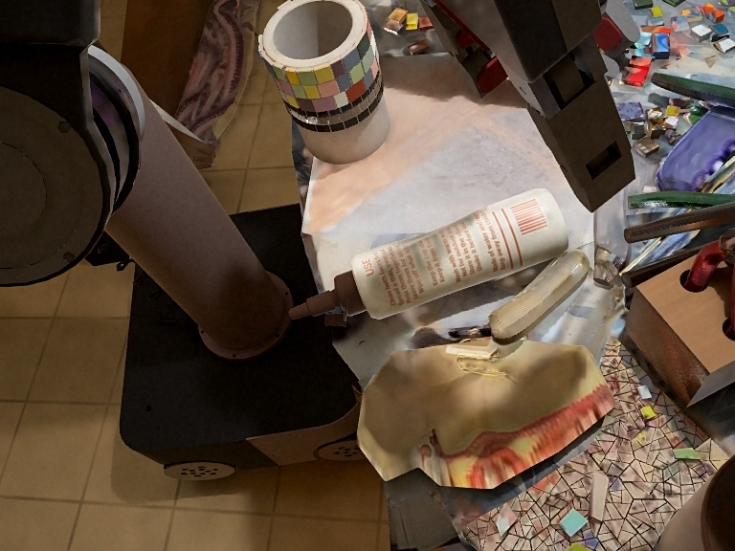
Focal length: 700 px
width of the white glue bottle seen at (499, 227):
5.8 cm
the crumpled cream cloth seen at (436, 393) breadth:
12.0 cm
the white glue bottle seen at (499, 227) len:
18.4 cm
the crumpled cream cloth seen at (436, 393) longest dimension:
19.7 cm
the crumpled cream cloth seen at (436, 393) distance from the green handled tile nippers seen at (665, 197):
26.8 cm
